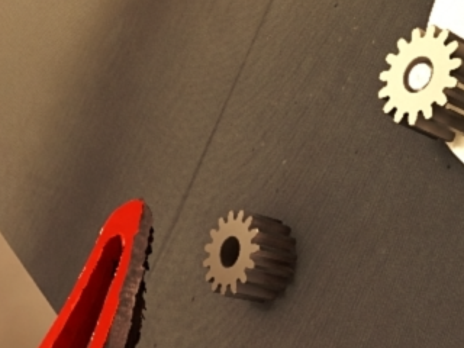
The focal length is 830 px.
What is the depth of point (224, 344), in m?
0.427
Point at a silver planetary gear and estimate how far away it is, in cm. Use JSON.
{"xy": [437, 116], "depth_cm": 32.3}
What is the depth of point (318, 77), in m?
0.430
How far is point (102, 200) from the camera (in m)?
0.556
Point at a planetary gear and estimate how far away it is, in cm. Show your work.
Position in the image: (242, 274)
Endpoints: (241, 300), (258, 214)
Apparent size = sqrt((258 - 241)**2 + (300 - 214)**2) = 88 px
Physical size ~ 4.3 cm
Depth = focal length * physical size / apparent size = 830 * 4.3 / 88 = 40.6 cm
